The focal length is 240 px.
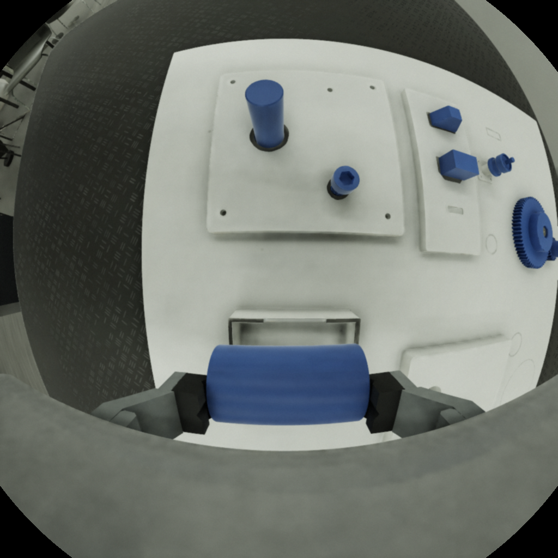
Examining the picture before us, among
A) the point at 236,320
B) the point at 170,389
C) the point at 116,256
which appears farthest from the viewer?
the point at 116,256

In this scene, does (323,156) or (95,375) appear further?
(95,375)

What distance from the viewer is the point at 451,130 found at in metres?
0.112

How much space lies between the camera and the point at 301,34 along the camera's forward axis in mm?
122

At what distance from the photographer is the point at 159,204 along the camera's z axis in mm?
131

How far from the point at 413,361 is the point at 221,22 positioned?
0.311 m

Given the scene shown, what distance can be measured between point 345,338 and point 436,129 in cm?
15.2

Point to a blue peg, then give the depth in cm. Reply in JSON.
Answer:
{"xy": [260, 110], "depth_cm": 8.1}

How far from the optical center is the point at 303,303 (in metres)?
0.134

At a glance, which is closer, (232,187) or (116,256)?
(232,187)

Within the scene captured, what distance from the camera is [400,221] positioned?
120 millimetres

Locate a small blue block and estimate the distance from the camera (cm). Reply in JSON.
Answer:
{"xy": [452, 119], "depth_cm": 10.0}

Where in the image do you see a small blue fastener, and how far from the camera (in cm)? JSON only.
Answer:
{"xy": [340, 183], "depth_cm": 10.1}

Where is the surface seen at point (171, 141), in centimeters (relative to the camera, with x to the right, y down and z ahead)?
(-6.9, -8.9, 12.7)

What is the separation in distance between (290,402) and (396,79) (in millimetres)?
212

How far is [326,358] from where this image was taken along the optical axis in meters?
0.082

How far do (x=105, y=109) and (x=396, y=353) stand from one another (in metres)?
0.298

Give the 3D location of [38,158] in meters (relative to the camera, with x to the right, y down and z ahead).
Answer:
(-0.249, -0.125, 0.134)

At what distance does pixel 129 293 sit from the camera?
0.469 feet

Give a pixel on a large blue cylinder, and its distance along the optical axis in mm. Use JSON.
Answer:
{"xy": [242, 392], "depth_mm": 74}

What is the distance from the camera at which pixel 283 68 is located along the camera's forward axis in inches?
4.74
